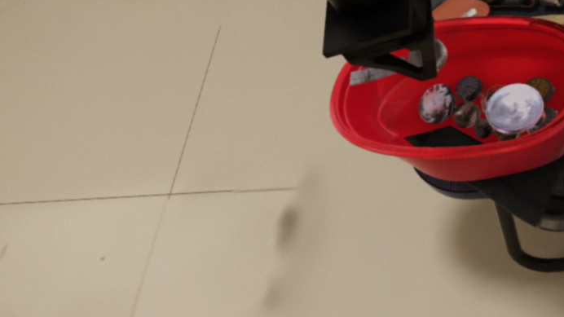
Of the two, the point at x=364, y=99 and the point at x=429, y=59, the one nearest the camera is the point at x=429, y=59.
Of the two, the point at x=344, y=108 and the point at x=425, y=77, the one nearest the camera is the point at x=425, y=77.
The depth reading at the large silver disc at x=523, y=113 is 24 inches.
